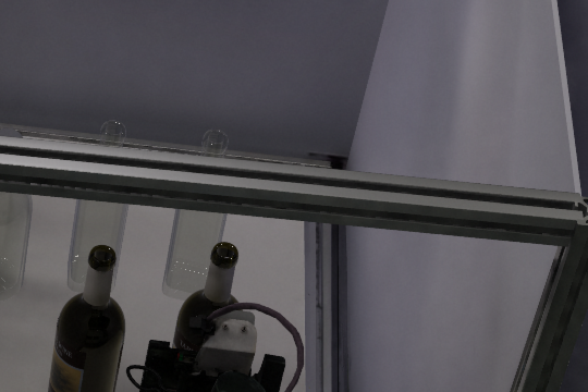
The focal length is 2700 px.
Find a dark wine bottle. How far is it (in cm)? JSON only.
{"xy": [103, 335], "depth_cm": 293.2}
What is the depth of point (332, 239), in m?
3.44
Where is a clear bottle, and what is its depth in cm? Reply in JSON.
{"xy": [1, 274], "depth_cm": 316.9}
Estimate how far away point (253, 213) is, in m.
2.01
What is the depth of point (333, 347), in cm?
331.0
